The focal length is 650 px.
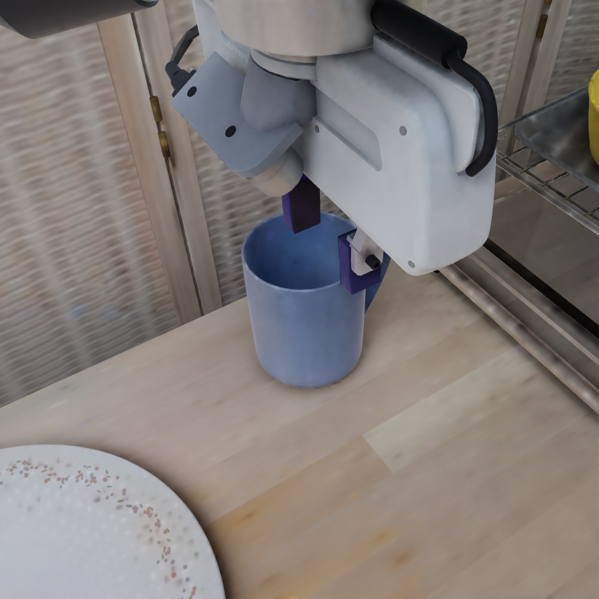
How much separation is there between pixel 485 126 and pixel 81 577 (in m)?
0.331

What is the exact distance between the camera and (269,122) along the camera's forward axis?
0.913ft

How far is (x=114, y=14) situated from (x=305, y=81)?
13.0 centimetres

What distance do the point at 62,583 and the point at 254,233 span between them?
0.794ft

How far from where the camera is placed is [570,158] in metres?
0.453

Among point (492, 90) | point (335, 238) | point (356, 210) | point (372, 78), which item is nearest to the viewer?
point (492, 90)

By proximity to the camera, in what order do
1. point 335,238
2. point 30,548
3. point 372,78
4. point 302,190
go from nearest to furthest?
point 372,78 < point 302,190 < point 30,548 < point 335,238

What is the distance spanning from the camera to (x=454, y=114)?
215mm

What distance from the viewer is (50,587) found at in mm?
371

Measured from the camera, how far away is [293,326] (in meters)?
0.415

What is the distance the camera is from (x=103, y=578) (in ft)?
1.223

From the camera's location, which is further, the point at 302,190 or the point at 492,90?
the point at 302,190

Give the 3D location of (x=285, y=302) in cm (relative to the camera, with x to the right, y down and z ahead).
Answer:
(-0.9, 0.2, 40.1)

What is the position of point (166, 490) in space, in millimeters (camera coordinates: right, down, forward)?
(-81, 116, 394)

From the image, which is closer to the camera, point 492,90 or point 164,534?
point 492,90

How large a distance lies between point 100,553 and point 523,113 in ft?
1.959

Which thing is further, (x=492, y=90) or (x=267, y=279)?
(x=267, y=279)

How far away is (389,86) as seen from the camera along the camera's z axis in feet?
0.733

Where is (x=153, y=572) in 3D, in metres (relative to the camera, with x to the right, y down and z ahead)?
(-0.083, 0.155, 0.367)

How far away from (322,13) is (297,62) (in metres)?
0.030

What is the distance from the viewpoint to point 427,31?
212 millimetres

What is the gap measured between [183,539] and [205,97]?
0.246 meters

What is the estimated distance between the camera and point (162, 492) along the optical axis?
394mm
